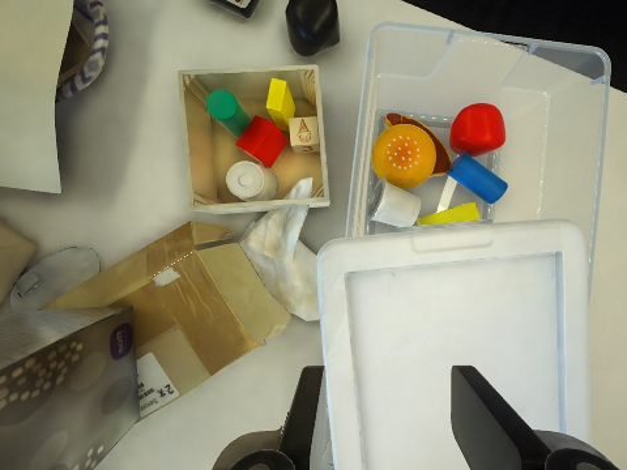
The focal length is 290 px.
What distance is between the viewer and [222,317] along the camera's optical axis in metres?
0.298

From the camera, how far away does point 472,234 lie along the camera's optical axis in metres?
0.195

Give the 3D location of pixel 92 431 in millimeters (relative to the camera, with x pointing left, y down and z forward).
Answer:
(169, 153, 249)

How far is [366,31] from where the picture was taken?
13.15 inches

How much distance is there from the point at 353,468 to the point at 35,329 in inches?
10.40

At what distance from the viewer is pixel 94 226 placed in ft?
1.186

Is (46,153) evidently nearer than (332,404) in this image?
No

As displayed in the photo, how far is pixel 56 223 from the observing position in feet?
1.197

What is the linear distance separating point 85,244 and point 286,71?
29.6 centimetres

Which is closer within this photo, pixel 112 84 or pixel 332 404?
pixel 332 404

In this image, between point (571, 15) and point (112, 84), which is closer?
point (112, 84)

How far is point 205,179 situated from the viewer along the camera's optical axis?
0.319 meters

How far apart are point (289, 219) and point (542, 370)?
0.859 feet

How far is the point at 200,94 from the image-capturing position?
0.310 meters

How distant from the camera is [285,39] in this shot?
0.342m

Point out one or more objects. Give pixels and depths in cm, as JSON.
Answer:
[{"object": "red block", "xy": [271, 137], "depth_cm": 31.1}, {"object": "red rounded toy", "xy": [474, 122], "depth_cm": 27.4}, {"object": "orange toy bun", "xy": [399, 159], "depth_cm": 29.7}, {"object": "green block", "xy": [231, 120], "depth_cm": 29.0}, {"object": "blue cylinder", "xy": [482, 187], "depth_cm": 29.3}]

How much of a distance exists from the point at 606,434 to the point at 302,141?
20.02 inches

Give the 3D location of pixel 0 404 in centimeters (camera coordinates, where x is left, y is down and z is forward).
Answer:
(17.2, 9.5, 18.6)
